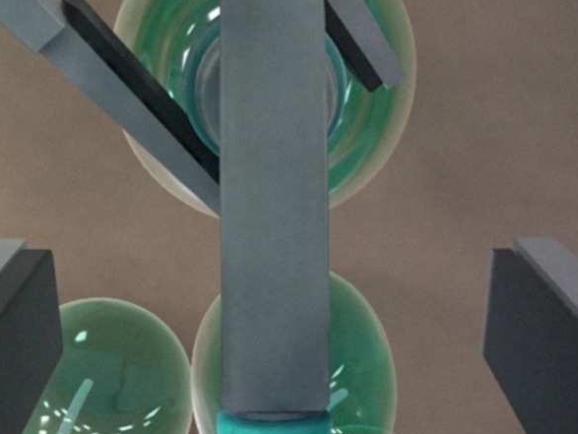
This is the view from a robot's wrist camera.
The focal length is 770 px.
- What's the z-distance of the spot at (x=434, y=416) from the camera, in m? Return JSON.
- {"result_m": 0.384}
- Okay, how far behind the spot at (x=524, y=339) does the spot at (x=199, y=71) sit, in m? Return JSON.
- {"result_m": 0.060}
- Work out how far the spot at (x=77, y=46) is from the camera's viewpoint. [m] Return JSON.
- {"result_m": 0.128}
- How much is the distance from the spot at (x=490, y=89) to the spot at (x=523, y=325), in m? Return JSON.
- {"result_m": 0.295}
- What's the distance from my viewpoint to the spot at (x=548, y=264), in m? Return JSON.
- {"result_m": 0.075}
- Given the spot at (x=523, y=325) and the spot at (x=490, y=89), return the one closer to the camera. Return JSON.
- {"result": "spot at (x=523, y=325)"}
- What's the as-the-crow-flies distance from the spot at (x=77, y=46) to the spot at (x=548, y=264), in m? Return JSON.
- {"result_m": 0.086}
